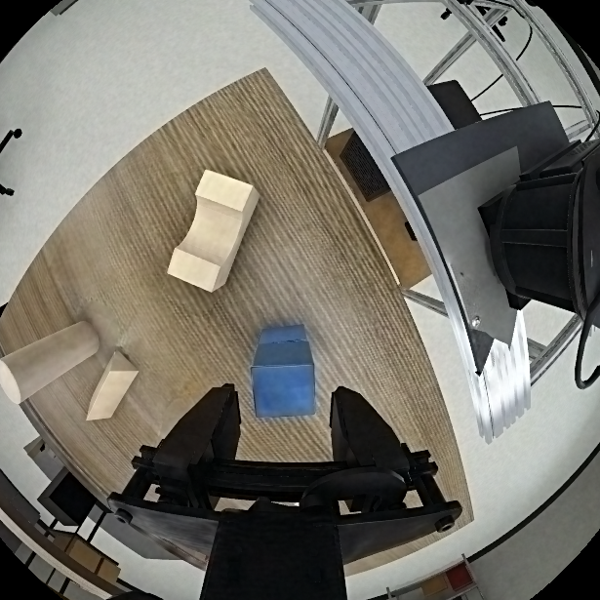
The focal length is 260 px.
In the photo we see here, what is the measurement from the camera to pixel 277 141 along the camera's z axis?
0.15 meters

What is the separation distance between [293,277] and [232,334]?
0.183 ft

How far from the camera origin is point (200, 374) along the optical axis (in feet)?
0.58

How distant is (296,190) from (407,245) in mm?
646

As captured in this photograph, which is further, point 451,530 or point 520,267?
point 451,530

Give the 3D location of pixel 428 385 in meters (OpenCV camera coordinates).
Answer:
(0.105, 0.070, 0.188)

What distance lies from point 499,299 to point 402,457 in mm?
169

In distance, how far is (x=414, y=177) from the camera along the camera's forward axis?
145 mm

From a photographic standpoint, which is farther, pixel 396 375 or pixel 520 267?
pixel 396 375

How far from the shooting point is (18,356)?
3.45 inches

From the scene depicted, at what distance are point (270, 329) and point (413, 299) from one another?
0.58 meters

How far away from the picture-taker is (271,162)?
0.15 meters

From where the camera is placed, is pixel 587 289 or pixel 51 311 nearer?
pixel 587 289

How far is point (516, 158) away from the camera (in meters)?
0.14

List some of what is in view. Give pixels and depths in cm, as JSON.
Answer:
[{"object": "wooden arch block", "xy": [234, 209], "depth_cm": 12.7}, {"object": "blue wooden cube", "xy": [290, 337], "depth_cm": 14.9}, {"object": "blue block", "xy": [289, 361], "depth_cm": 11.8}, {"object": "wooden triangular prism", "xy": [122, 369], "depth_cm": 16.0}, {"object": "tall wooden cylinder", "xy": [12, 374], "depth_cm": 7.8}]

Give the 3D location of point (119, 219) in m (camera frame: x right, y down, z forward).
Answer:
(-0.129, -0.058, 0.151)

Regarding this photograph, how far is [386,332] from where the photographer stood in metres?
0.18

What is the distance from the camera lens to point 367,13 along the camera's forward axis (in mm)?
157
